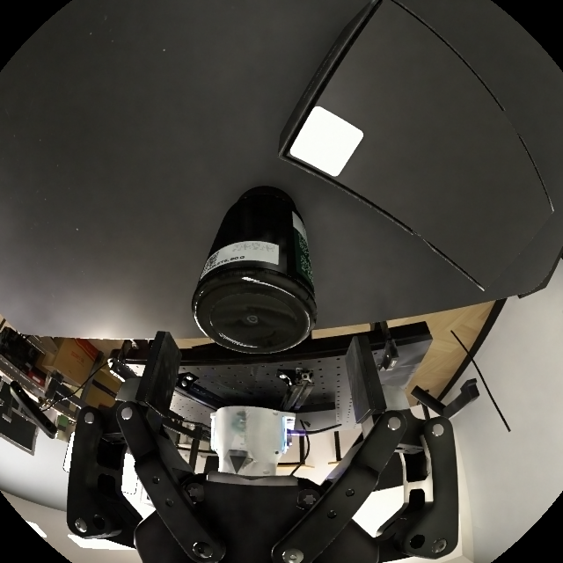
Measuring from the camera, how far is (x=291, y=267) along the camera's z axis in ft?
0.357

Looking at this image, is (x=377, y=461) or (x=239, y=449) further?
(x=239, y=449)

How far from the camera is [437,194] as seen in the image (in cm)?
10.7

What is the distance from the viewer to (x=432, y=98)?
0.073 m

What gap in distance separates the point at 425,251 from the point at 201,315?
0.749ft

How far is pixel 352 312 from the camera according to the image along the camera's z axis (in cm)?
29.2

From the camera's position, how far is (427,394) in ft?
1.533

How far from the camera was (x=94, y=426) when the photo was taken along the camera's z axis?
63mm

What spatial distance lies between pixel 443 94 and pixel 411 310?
0.274 meters

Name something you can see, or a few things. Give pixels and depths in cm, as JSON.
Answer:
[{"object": "bottle", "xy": [240, 313], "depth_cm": 11.6}]

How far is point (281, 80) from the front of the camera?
127 millimetres

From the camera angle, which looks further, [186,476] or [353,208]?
[353,208]

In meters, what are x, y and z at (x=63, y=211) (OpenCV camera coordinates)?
(-0.244, -0.078, 0.185)

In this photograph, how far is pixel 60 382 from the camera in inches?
15.83

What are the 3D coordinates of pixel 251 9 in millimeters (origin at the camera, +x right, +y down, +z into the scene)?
(-20, -184, 87)

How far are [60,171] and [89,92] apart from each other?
8.9 cm

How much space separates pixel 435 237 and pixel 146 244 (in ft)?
0.829

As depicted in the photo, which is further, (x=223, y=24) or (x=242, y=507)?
(x=223, y=24)
